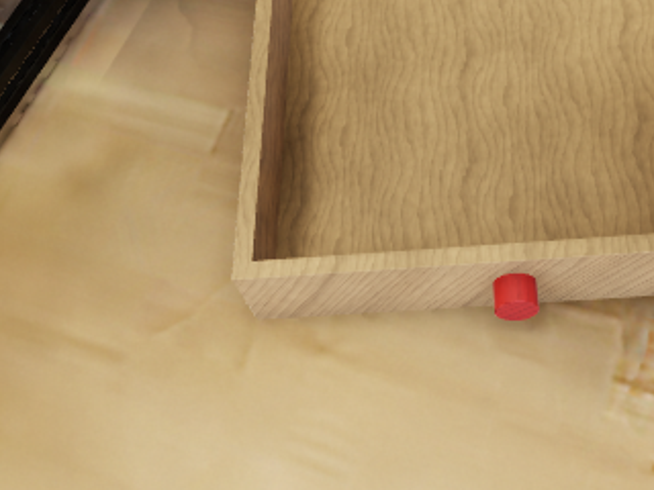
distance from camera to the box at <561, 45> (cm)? 41.0 centimeters.
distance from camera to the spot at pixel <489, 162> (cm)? 38.4 centimeters.
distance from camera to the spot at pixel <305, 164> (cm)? 40.4 centimeters.
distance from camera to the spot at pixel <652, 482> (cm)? 30.0 centimeters.
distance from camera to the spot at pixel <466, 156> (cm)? 38.8 centimeters.
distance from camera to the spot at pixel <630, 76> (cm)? 39.3 centimeters.
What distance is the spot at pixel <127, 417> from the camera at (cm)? 35.9 centimeters.
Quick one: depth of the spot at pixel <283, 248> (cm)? 38.2 centimeters.
